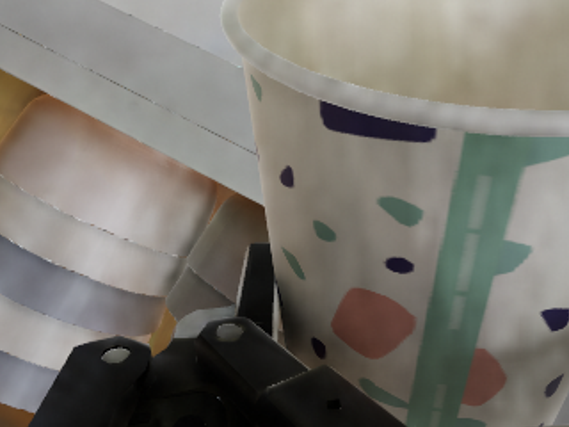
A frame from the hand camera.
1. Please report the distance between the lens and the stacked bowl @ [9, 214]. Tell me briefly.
The camera is 17 inches from the stacked bowl @ [9, 214].
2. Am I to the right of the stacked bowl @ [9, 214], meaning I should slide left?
Yes
